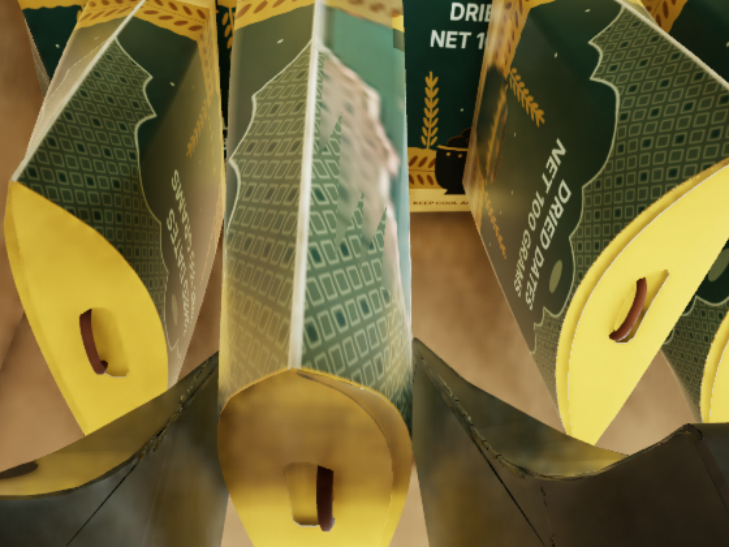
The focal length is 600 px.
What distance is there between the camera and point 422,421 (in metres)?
0.124

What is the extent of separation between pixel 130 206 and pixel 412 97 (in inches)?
6.26

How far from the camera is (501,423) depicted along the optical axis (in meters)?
0.088

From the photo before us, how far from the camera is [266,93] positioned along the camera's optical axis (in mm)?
114

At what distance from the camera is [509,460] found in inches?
2.79

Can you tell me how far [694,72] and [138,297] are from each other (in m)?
0.154

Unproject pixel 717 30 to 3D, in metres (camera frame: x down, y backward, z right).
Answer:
(-0.078, -0.194, 0.114)

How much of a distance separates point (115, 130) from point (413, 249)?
186 millimetres

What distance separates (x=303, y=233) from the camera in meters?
0.073

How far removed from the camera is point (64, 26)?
0.795 feet

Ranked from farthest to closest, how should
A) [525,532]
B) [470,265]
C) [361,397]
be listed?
[470,265] > [361,397] > [525,532]

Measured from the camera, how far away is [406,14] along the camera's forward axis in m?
0.252

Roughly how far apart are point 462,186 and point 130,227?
0.644 feet

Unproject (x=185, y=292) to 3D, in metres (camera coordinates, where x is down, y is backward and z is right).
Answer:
(0.006, -0.205, -0.061)

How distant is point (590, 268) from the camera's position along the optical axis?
170 mm

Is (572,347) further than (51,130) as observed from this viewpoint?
Yes

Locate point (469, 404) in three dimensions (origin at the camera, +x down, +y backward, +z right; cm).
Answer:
(2.1, -9.7, 1.7)

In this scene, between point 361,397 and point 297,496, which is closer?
point 361,397

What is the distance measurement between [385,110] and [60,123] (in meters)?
0.077

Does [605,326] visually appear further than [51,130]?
Yes

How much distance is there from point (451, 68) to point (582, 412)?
15.4 cm

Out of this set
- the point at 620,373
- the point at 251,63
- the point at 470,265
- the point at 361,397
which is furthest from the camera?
the point at 470,265

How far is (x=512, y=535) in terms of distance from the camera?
2.69 inches
